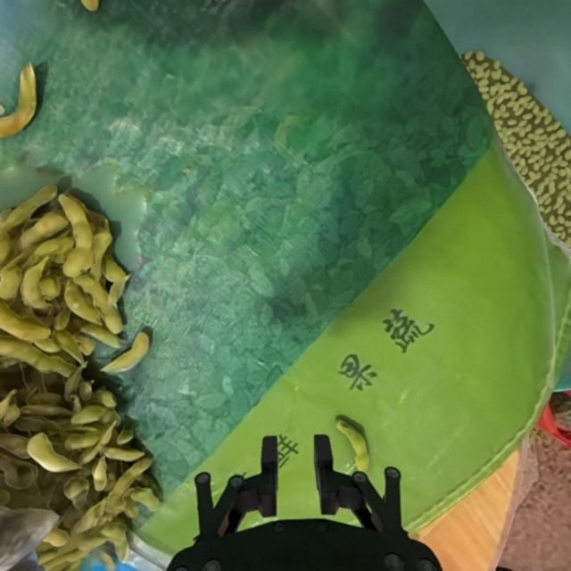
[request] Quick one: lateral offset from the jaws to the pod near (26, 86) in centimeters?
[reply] left by 16.4 cm
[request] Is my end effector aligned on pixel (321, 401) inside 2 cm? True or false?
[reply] false
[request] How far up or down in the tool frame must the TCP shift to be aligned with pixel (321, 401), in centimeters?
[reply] down by 2.7 cm
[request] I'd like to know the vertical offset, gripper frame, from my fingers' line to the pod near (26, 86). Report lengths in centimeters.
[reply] up by 19.9 cm
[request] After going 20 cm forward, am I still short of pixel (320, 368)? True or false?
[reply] false
